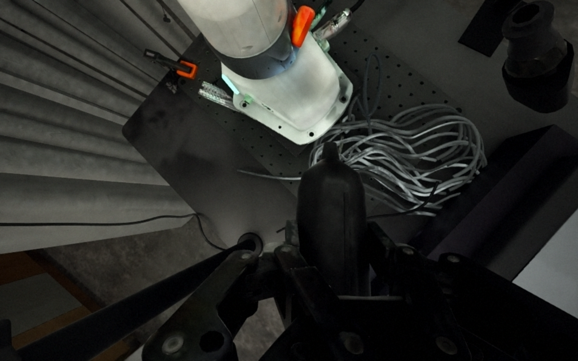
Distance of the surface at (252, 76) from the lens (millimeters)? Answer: 337 millimeters
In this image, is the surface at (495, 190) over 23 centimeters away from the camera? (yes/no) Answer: yes
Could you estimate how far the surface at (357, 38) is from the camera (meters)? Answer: 0.452 meters
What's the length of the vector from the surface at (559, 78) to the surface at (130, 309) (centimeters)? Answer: 27.2 centimeters
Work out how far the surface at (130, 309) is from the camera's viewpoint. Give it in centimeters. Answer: 19.1 centimeters
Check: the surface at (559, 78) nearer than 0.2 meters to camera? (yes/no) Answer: yes
